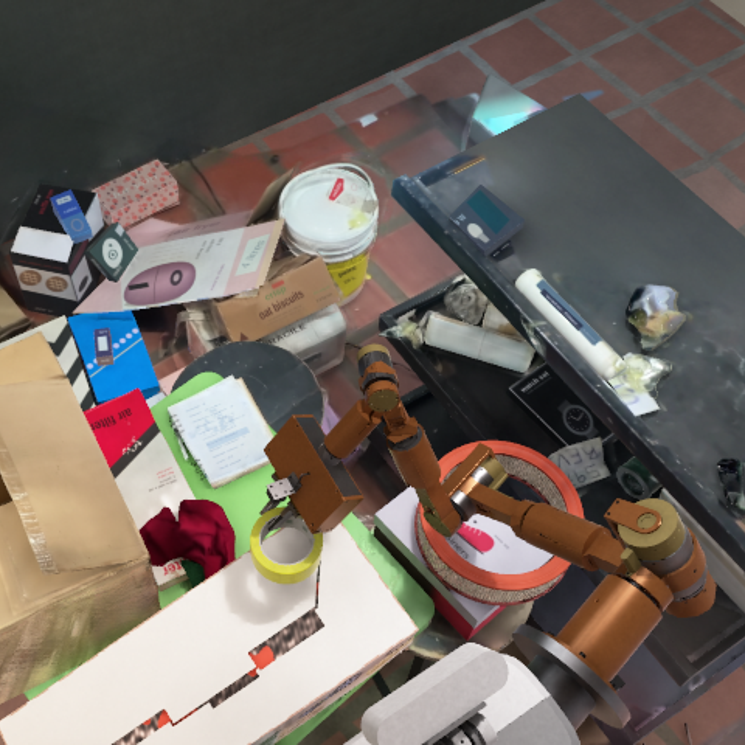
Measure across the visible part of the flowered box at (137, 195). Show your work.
Physical size ≈ 14.7 cm
Edge pixels: (127, 173), (147, 215)
Apparent size = √((147 − 127)² + (215 − 173)²) = 47 px
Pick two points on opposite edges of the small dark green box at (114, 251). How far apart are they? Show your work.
Physical size ≈ 13.4 cm
Edge pixels: (97, 269), (129, 237)
Apparent size = √((129 − 97)² + (269 − 237)²) = 45 px
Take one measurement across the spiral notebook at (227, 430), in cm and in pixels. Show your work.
Physical size ≈ 17.8 cm
Edge pixels: (183, 453), (260, 414)
Apparent size = √((260 − 183)² + (453 − 414)²) = 86 px
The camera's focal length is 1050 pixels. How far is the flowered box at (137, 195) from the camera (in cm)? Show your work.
Distance from the camera = focal length × physical size / apparent size = 1050 × 14.7 / 47 = 328.4 cm
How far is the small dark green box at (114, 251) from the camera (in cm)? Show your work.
Distance from the camera = focal length × physical size / apparent size = 1050 × 13.4 / 45 = 312.7 cm
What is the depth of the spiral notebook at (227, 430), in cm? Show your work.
Distance from the camera = focal length × physical size / apparent size = 1050 × 17.8 / 86 = 217.3 cm
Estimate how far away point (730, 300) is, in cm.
181.6
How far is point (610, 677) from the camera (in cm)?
127.8
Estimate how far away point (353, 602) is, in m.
1.617
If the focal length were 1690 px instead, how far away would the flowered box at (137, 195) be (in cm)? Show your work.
Distance from the camera = focal length × physical size / apparent size = 1690 × 14.7 / 47 = 528.6 cm
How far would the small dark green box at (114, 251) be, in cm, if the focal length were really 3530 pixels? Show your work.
Distance from the camera = focal length × physical size / apparent size = 3530 × 13.4 / 45 = 1051.2 cm
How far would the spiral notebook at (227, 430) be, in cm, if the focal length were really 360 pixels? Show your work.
Distance from the camera = focal length × physical size / apparent size = 360 × 17.8 / 86 = 74.5 cm
